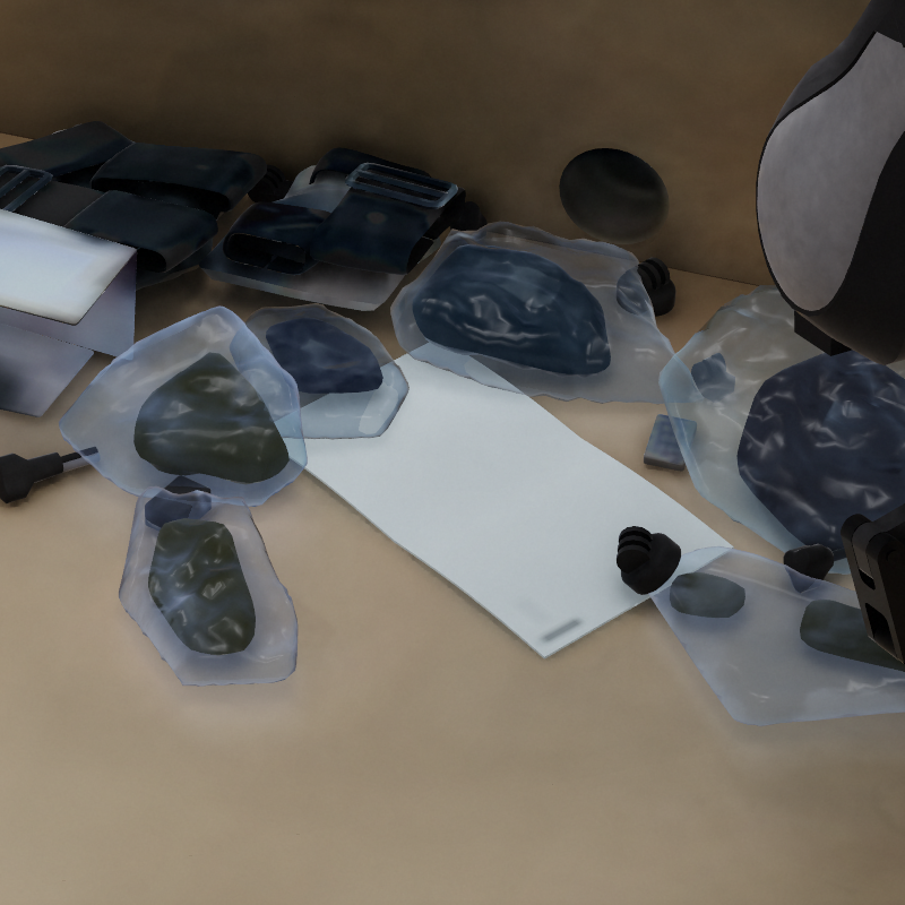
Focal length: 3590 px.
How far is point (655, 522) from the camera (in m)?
1.57
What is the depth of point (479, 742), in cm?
146.6
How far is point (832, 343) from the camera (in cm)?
135.4
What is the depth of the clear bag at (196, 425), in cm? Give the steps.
Physical size ≈ 9.4 cm
Endpoints: (125, 490), (274, 357)
Size in pixels = √((274 − 125)² + (490 − 357)²) = 200 px
Distance from the camera = focal length × physical size / size in pixels = 3590 × 9.4 / 200 = 168.7 cm
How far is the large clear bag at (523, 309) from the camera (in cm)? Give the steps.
Physical size ≈ 12.2 cm
Endpoints: (408, 284), (669, 342)
Size in pixels = √((669 − 408)² + (342 − 284)²) = 267 px
Distance from the camera = focal length × physical size / size in pixels = 3590 × 12.2 / 267 = 164.0 cm
